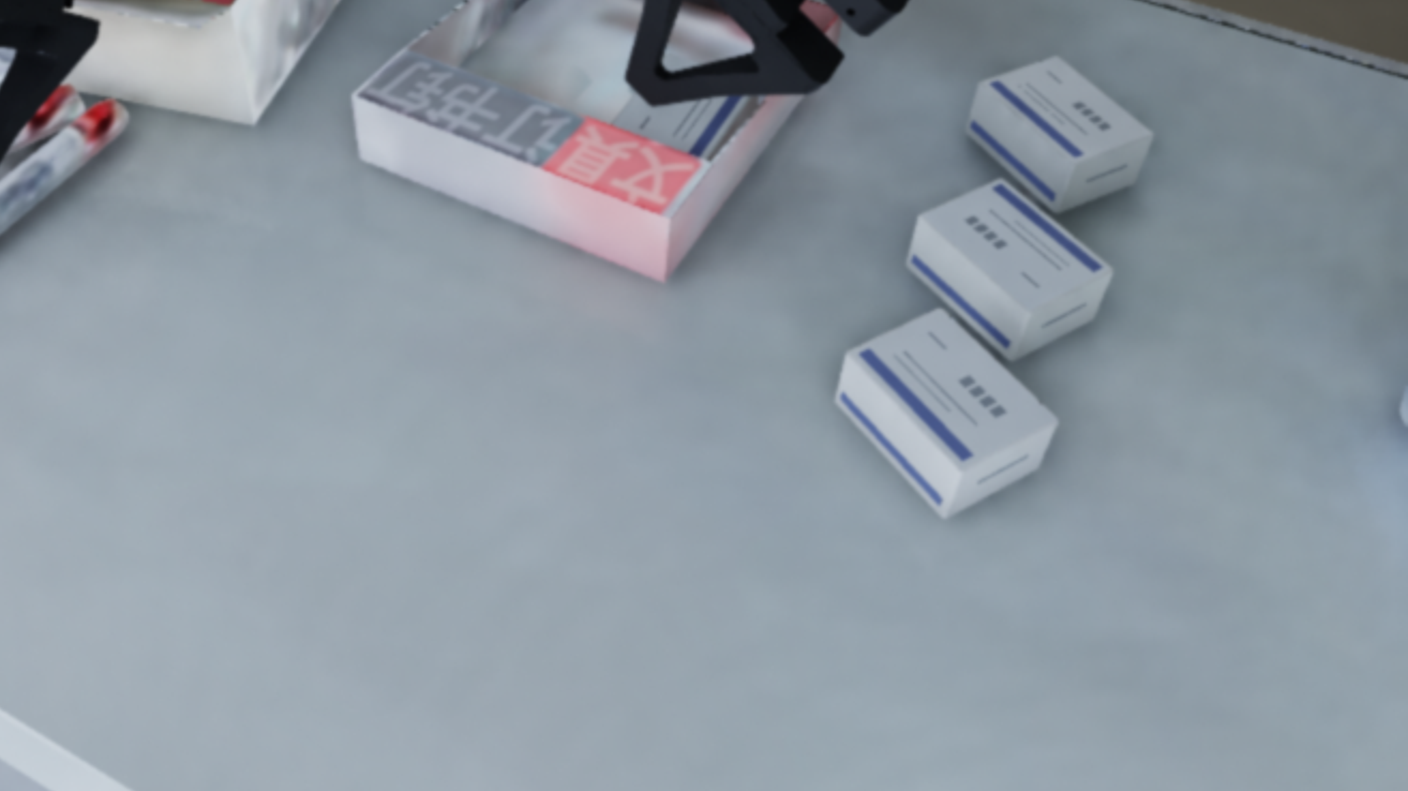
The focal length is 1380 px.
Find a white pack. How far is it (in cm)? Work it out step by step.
Position in the image: (1076, 140)
Endpoints: (988, 79), (1122, 187)
Apparent span = √((1122 - 988)² + (187 - 79)²) = 172 px
Real span ≈ 6.4 cm
Distance from the camera = focal length · real span / apparent span = 1380 · 6.4 / 172 = 51.3 cm
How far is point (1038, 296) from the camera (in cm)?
44.4
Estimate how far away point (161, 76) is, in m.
0.525
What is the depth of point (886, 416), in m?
0.419
